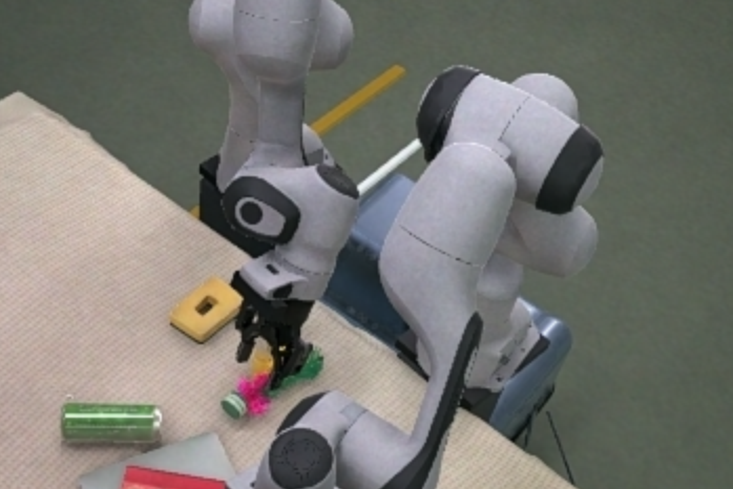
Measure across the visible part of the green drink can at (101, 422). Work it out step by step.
Physical size ~ 14.3 cm
Endpoints: (60, 422), (161, 422)
Size in pixels = 161 - 60 = 101 px
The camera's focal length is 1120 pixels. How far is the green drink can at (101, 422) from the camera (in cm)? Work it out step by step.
Depth = focal length * physical size / size in pixels = 1120 * 14.3 / 101 = 158.6 cm
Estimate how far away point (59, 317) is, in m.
1.79
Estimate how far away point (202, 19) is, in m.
1.70
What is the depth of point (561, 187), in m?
1.21
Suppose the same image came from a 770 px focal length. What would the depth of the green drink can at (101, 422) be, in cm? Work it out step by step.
Depth = focal length * physical size / size in pixels = 770 * 14.3 / 101 = 109.0 cm
